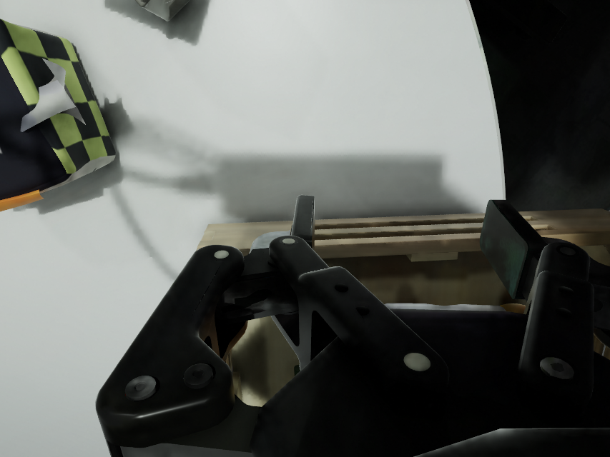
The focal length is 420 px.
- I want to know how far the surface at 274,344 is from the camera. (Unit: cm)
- ~33.4 centimetres
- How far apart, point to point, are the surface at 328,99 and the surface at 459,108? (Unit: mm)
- ~92 millimetres
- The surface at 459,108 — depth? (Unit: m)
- ~0.290 metres
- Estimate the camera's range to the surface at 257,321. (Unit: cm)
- ~32.6 centimetres
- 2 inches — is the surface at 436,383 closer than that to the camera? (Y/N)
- N
